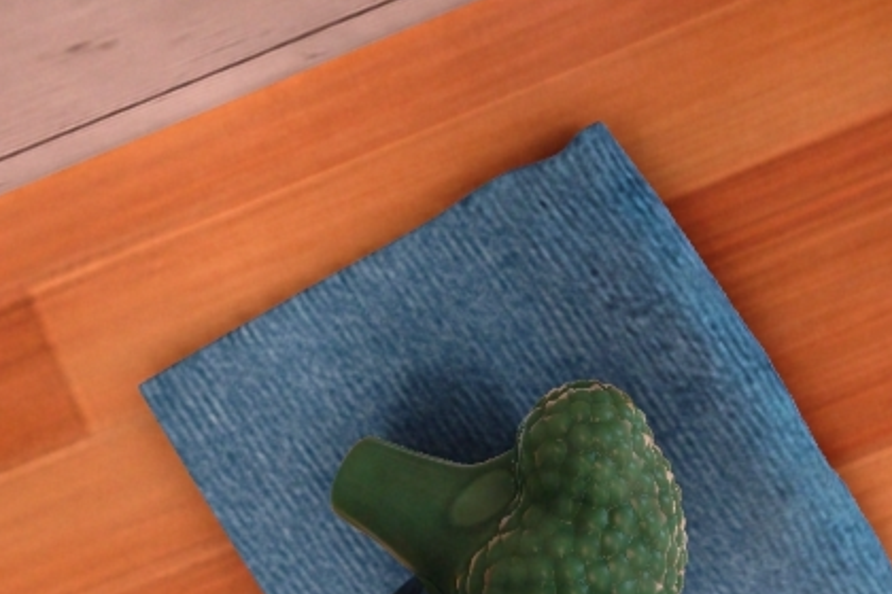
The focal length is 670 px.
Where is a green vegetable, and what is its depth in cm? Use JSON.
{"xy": [527, 563], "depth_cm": 7.9}
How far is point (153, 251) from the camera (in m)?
0.125
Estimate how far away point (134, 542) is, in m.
0.127
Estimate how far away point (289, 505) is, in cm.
12.2
